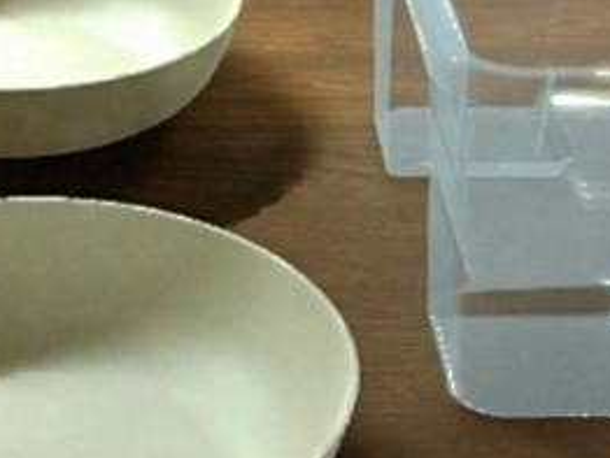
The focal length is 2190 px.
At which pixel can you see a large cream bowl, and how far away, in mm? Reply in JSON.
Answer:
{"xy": [15, 8], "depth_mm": 1009}

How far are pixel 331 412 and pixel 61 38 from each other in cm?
35.0

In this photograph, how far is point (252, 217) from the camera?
86.8cm

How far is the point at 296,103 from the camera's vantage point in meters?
0.958

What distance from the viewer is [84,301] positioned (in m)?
0.771

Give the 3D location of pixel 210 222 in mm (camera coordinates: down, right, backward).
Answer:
(-3, -37, -862)

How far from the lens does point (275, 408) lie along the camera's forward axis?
0.727 m

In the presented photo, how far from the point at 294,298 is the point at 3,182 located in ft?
0.637

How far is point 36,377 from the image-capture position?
29.53 inches

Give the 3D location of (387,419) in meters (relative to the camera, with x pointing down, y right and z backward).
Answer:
(0.065, 0.028, -0.751)

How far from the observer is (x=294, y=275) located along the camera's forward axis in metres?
0.732

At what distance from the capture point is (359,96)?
0.967 meters

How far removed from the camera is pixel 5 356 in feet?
2.486
